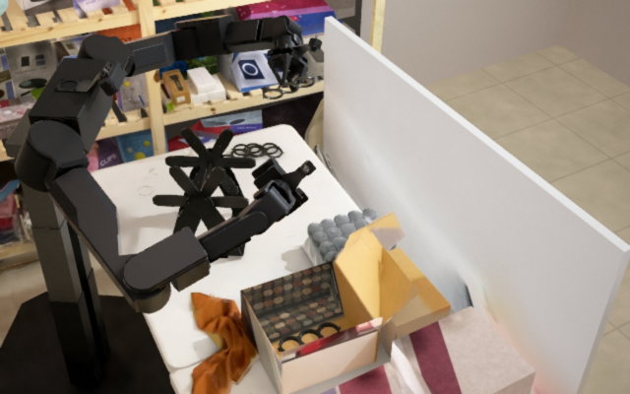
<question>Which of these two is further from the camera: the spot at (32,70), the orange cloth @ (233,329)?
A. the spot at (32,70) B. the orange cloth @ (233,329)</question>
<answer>A</answer>
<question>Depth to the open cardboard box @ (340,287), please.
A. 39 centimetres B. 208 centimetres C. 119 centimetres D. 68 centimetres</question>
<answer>B</answer>
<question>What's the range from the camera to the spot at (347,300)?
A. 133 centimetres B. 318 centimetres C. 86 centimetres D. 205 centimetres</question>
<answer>D</answer>
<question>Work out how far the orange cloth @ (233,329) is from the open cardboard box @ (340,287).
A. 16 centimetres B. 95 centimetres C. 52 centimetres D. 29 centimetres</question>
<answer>D</answer>
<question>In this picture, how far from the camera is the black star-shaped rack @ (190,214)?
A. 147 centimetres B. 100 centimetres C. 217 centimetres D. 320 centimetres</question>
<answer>C</answer>
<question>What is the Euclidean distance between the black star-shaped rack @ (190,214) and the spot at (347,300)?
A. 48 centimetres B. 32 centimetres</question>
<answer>A</answer>
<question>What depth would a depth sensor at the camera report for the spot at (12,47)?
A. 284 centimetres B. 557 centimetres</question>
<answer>A</answer>
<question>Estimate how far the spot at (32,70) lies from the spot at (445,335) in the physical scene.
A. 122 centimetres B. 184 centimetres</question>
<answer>B</answer>
